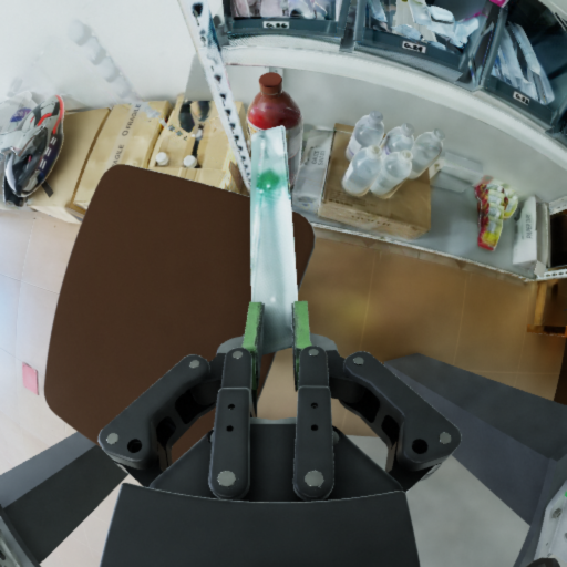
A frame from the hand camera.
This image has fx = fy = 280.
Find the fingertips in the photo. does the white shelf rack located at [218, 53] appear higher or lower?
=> higher
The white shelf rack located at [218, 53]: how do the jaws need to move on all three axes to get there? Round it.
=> 0.07 metres to the left, 0.20 metres up and 0.21 metres forward
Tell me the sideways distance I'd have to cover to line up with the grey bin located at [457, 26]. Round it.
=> 0.19 metres to the right
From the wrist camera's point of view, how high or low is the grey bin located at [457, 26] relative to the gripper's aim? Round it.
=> 0.25 metres up
